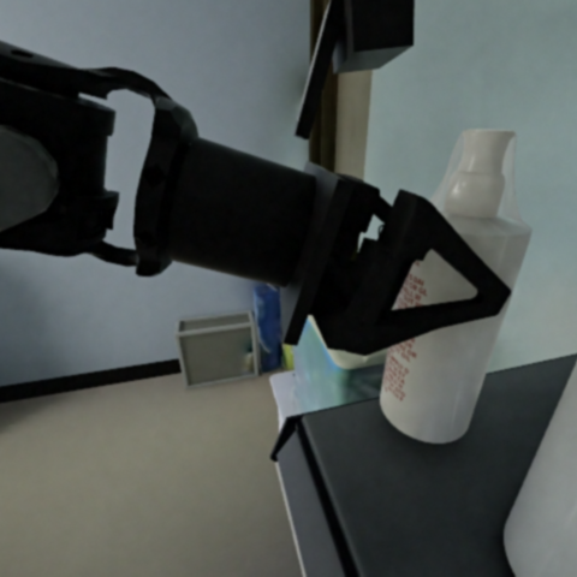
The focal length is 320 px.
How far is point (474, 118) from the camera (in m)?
0.58
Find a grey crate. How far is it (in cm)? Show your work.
Pixel: (210, 345)
Edges: (177, 355), (255, 343)
Apparent size = √((255 − 177)² + (355 − 343)²) = 79 px
Real size ≈ 42.9 cm
Depth = focal length × real size ÷ apparent size = 320 × 42.9 ÷ 79 = 173.8 cm
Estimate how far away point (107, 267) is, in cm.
166.8
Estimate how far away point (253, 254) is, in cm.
13.6
